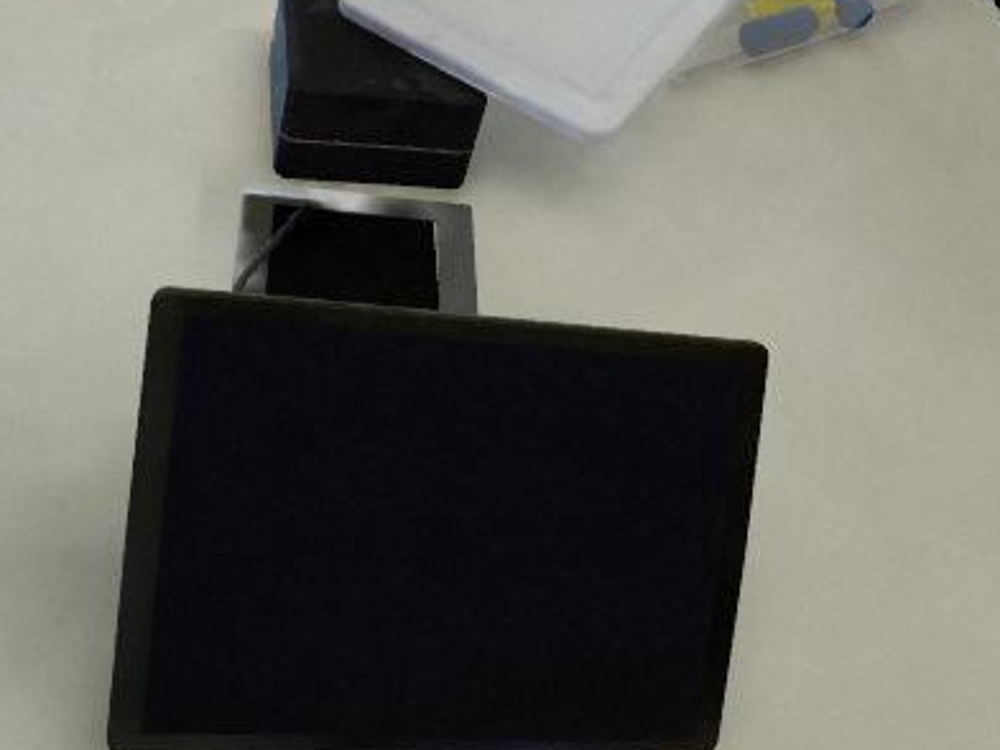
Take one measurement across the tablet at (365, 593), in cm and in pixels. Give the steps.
Physical size ≈ 25.4 cm
Edges: (122, 570), (734, 628)
Size in pixels = √((734 − 122)² + (628 − 570)²) = 615 px
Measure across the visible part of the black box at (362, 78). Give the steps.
Physical size ≈ 12.4 cm
Edges: (270, 72), (469, 85)
Size in pixels = √((469 − 270)² + (85 − 72)²) = 199 px
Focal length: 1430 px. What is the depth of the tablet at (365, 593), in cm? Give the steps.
Depth = focal length × physical size ÷ size in pixels = 1430 × 25.4 ÷ 615 = 59.1 cm
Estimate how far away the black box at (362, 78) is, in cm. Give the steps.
Depth = focal length × physical size ÷ size in pixels = 1430 × 12.4 ÷ 199 = 89.1 cm
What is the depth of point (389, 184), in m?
0.878
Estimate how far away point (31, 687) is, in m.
0.604
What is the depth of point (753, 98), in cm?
106.0
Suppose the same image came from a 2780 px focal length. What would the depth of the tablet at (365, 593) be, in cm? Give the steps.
Depth = focal length × physical size ÷ size in pixels = 2780 × 25.4 ÷ 615 = 114.8 cm
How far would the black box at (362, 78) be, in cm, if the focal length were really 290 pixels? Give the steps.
Depth = focal length × physical size ÷ size in pixels = 290 × 12.4 ÷ 199 = 18.1 cm
